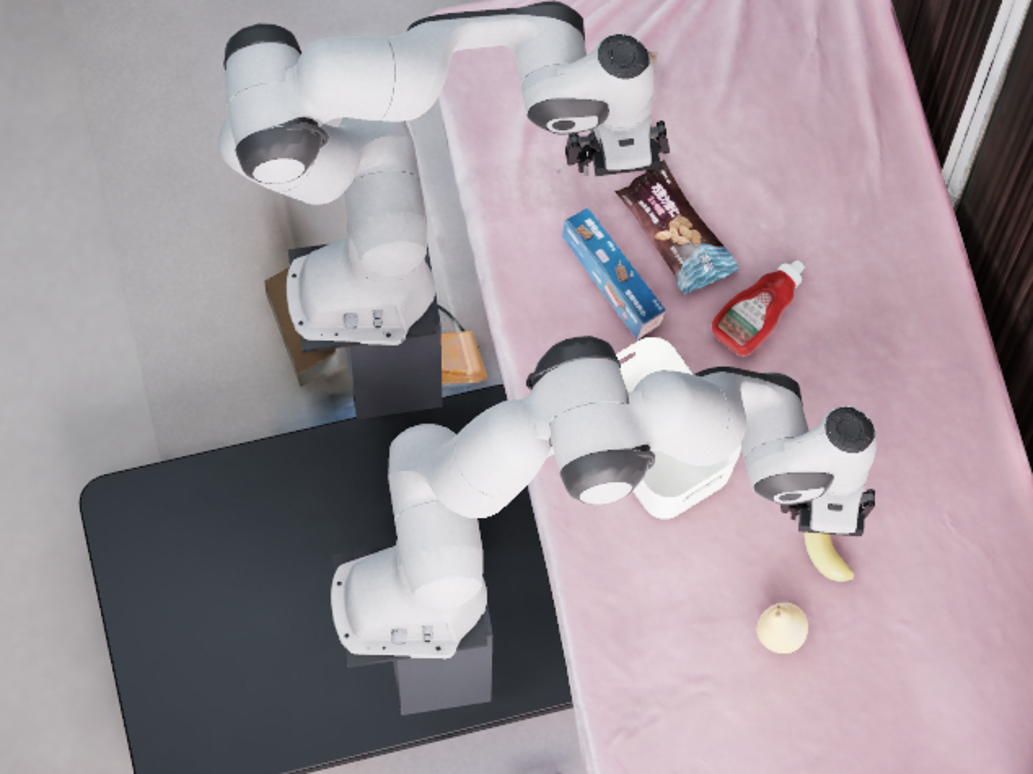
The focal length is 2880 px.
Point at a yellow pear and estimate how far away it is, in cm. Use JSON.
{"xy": [779, 626], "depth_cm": 410.3}
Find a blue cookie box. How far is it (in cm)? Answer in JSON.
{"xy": [649, 315], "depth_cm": 433.3}
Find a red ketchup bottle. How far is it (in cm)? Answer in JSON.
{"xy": [773, 294], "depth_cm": 437.7}
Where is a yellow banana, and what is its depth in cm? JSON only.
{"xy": [826, 558], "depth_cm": 420.8}
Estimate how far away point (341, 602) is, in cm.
416.7
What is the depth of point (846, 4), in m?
4.645
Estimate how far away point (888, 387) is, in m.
4.366
